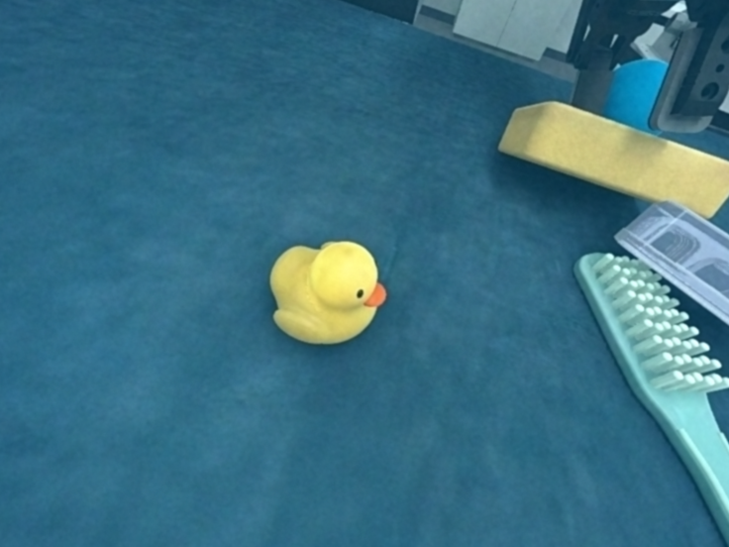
[request] hey which is further back, the yellow sponge @ x=547, y=129 or the yellow duck @ x=321, y=279
Tell me briefly.
[reply] Farther: the yellow sponge
[request] Find the distance between point x=12, y=206 and the camera. No need to be exact. Answer in a sentence.
[reply] The camera is 13cm from point x=12, y=206.
[request] Work out how far point x=690, y=64 is from the camera's viewpoint. No need to be exact. Tell me briefly.
[reply] Maybe 11cm.
[request] dist the yellow duck @ x=321, y=279 to point x=391, y=4? No need to be exact. Tell me briefly.
[reply] Somewhere around 42cm.
[request] Estimate the distance that separates the yellow sponge @ x=547, y=129 and point x=12, y=206. No need to be exact. Tell me briefly.
[reply] Estimated: 23cm.
[request] Estimate, in the real 3D scene, the distance from point x=494, y=485 to point x=591, y=300. No need to be exact. Answer in a sentence.
[reply] It's about 10cm.
